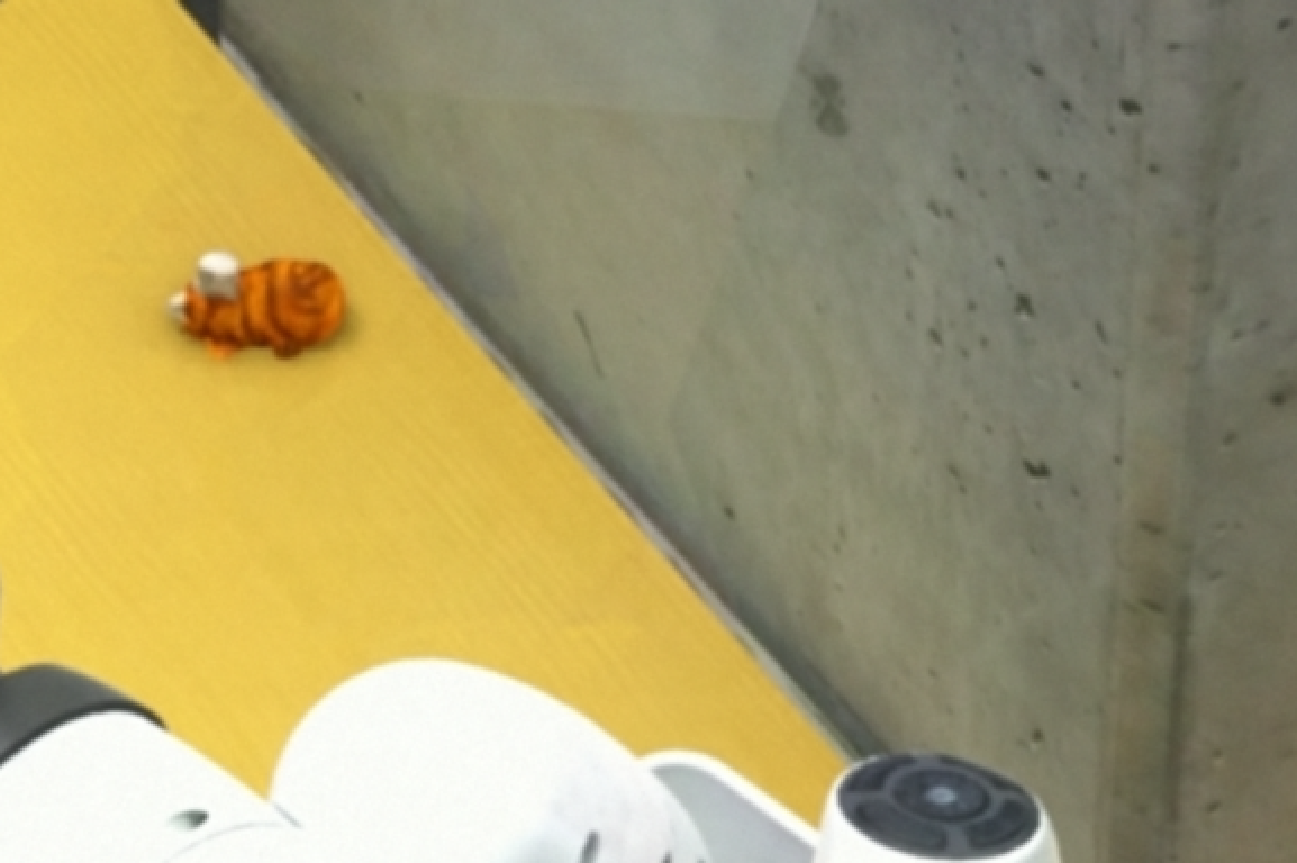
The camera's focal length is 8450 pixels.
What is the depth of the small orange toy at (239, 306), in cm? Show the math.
Real span ≈ 7.5 cm
Endpoints: (168, 300), (341, 317)
Apparent span = √((341 − 168)² + (317 − 300)²) = 174 px
Distance = focal length × real span / apparent span = 8450 × 7.5 / 174 = 364.2 cm
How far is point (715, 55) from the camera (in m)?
3.37
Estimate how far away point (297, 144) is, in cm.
377.1
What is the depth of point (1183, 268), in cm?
310.8
